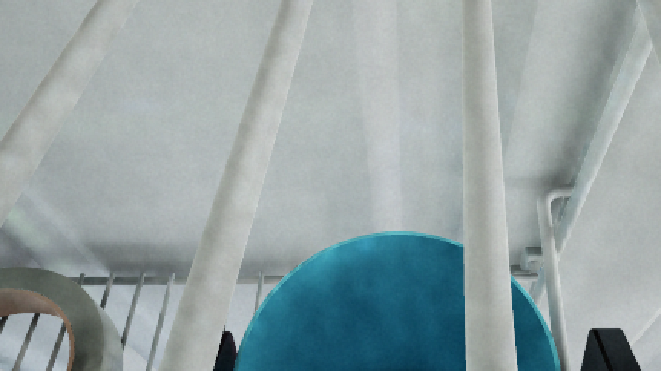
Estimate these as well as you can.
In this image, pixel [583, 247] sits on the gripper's right.
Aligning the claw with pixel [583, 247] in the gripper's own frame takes 7.5 centimetres to the right and 3.6 centimetres down.
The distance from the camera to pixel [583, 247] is 23.8 centimetres.
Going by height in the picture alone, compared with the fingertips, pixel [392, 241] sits higher.
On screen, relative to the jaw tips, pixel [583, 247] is higher.
